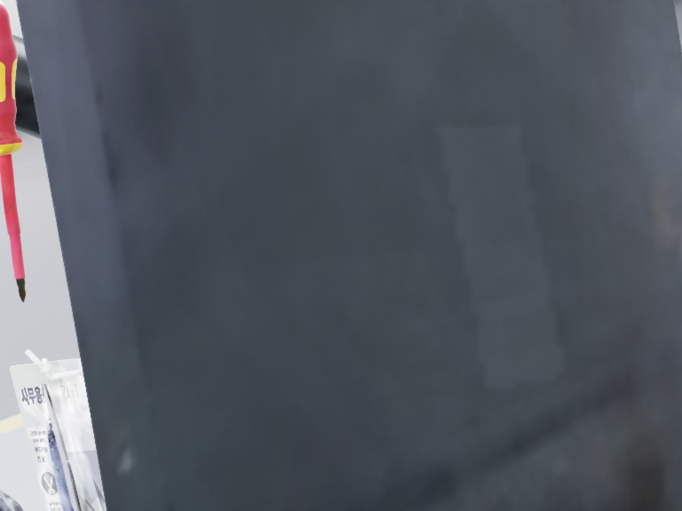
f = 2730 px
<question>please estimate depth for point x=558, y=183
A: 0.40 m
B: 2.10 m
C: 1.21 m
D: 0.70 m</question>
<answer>B</answer>
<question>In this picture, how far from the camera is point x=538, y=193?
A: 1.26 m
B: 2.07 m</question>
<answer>B</answer>
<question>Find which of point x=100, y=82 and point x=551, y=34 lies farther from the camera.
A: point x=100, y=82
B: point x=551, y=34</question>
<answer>B</answer>
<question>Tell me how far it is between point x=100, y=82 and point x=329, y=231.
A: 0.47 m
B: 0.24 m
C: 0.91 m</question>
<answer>B</answer>
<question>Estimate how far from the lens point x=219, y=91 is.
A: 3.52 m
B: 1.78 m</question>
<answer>B</answer>
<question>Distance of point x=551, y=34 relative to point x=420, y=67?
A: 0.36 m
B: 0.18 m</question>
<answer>B</answer>
